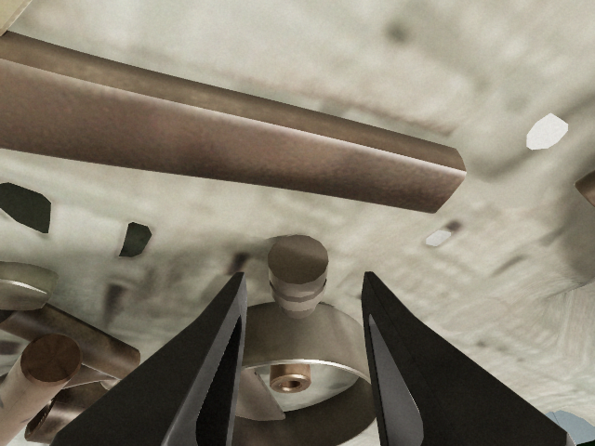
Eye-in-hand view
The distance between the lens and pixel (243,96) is 9 centimeters.
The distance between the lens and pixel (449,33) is 9 centimeters.
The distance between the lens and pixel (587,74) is 10 centimeters.
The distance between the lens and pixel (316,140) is 9 centimeters.
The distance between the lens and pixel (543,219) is 14 centimeters.
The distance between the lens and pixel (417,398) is 8 centimeters.
